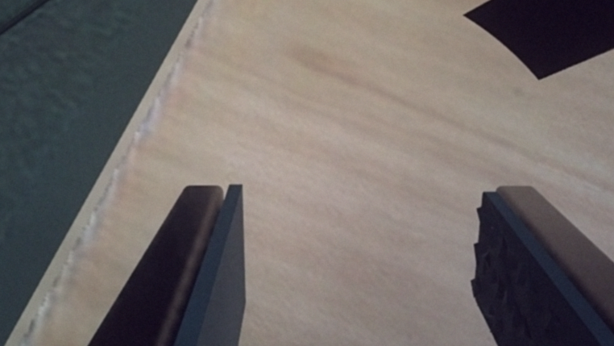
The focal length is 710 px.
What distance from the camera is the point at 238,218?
10.2cm

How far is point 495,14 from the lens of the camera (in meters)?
0.02

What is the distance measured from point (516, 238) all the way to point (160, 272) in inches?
1.76

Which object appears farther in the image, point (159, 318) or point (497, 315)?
point (497, 315)

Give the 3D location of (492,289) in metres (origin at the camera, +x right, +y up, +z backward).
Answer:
(0.027, -0.017, -0.101)

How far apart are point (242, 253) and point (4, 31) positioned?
1001 mm

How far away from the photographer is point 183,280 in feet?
0.25

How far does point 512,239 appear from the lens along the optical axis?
0.299 feet

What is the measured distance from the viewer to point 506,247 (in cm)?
9.4

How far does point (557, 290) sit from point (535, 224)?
0.02 metres

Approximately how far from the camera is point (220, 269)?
8.0 cm

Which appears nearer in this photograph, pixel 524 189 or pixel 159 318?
pixel 159 318

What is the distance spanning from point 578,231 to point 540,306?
0.01 metres

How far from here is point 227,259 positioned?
0.09 metres

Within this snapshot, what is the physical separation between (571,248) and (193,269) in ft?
0.15

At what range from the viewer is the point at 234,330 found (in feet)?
0.31

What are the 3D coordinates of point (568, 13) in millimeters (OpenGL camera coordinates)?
(6, 4, -17)

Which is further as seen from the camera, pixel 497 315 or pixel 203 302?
pixel 497 315

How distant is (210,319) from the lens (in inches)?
2.84

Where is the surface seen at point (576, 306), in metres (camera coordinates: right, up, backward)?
(0.027, -0.014, -0.071)
